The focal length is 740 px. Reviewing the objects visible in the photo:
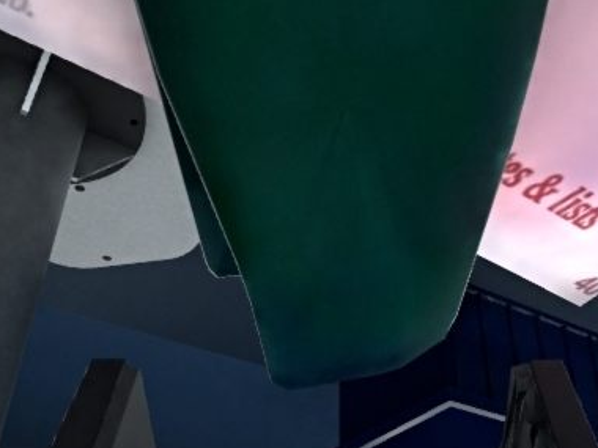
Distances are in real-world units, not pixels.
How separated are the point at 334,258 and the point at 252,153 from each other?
1.29 inches

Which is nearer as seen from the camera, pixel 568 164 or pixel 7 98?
pixel 568 164

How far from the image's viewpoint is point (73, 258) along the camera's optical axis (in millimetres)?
1025

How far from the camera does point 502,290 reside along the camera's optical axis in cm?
163.4

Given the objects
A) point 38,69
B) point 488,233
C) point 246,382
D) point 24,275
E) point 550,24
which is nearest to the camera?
point 550,24

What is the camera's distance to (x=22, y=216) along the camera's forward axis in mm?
651

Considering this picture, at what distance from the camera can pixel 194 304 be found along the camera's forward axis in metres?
1.722

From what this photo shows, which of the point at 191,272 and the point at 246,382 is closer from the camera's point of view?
the point at 191,272

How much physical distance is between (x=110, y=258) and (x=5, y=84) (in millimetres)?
359

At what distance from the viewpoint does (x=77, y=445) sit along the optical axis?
0.409 feet

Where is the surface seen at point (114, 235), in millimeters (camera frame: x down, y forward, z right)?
(15, 978, -242)

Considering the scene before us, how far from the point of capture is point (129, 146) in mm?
827

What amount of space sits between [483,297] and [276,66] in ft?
5.130

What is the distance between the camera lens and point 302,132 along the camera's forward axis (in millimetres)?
152

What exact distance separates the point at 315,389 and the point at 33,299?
4.963ft

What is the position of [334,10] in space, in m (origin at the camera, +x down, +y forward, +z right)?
(-0.039, 0.134, 0.006)

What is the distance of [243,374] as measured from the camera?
201.8 centimetres

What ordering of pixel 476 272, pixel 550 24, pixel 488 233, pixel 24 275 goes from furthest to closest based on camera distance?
pixel 476 272 > pixel 24 275 > pixel 488 233 > pixel 550 24

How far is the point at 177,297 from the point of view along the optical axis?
1.701m

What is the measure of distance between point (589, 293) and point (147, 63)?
0.534 ft

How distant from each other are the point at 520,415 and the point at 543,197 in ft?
0.302

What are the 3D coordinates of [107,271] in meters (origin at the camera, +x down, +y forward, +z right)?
(0.103, 1.620, -0.414)

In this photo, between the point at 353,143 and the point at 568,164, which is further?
the point at 568,164
